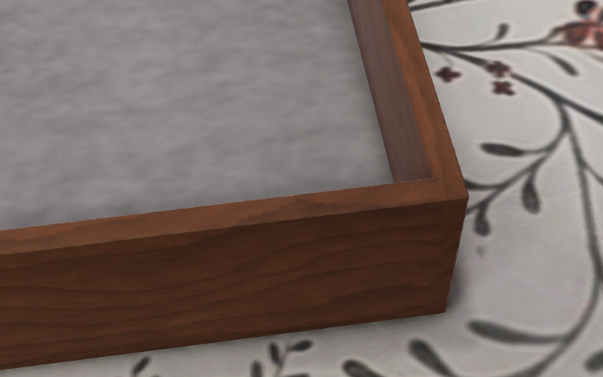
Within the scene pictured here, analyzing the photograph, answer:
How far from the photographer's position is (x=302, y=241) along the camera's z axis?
0.123 metres

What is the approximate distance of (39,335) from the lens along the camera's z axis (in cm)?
13.3

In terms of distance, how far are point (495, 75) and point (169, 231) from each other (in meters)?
0.086

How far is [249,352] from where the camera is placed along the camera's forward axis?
0.464 feet

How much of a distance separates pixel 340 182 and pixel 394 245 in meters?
0.030

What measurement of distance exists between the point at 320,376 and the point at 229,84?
59 mm

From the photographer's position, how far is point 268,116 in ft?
0.539

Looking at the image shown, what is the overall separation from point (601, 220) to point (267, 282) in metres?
0.062

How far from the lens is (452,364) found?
140 millimetres

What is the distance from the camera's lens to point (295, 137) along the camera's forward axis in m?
0.161

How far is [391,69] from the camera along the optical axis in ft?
0.473

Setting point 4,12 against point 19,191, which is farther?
point 4,12

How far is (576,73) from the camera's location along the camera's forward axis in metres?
0.178

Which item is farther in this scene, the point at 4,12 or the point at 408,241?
the point at 4,12

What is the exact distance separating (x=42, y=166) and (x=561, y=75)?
0.325 ft

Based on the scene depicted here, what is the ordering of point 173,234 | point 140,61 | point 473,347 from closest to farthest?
point 173,234 < point 473,347 < point 140,61

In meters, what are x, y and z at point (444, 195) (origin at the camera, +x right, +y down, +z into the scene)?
(0.019, 0.001, 0.121)

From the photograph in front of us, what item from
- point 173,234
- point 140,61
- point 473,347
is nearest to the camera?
point 173,234

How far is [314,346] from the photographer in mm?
142

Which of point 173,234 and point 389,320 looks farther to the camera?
point 389,320

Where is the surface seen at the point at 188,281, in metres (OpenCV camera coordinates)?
(-0.016, 0.013, 0.127)

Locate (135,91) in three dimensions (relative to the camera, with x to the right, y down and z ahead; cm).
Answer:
(-3.1, -1.8, 16.9)

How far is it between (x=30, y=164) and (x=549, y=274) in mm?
90
